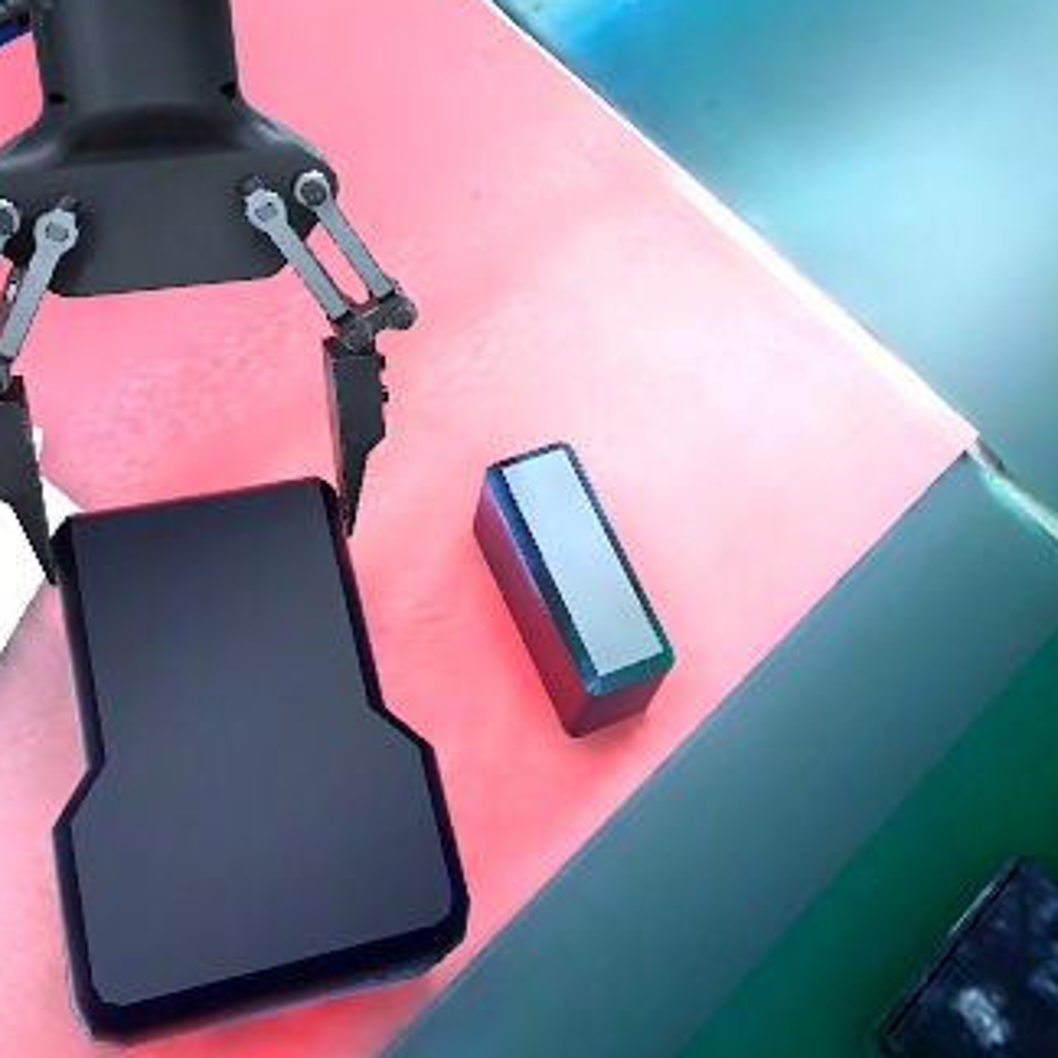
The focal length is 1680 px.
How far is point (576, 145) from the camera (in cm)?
67.0
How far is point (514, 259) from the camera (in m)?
0.637
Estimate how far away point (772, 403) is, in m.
0.635
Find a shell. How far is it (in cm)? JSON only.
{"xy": [266, 804], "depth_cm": 44.5}
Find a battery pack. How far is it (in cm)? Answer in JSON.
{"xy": [517, 533], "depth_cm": 53.3}
